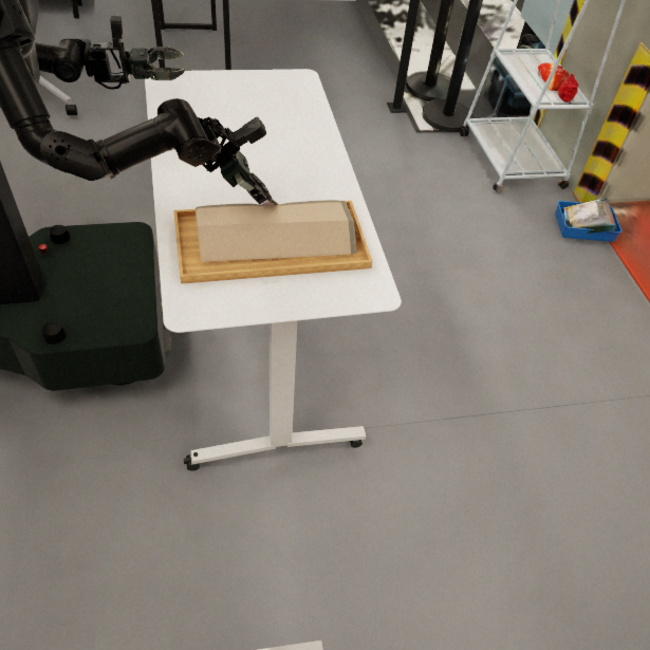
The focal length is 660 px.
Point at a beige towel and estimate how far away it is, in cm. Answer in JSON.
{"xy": [308, 230], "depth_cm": 174.3}
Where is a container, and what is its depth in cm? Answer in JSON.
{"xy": [598, 226], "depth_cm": 318.0}
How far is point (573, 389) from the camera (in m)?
2.647
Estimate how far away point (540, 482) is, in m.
2.356
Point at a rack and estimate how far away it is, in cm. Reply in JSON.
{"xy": [519, 142], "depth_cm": 320.2}
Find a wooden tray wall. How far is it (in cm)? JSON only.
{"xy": [222, 275], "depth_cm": 167.1}
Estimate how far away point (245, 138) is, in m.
1.572
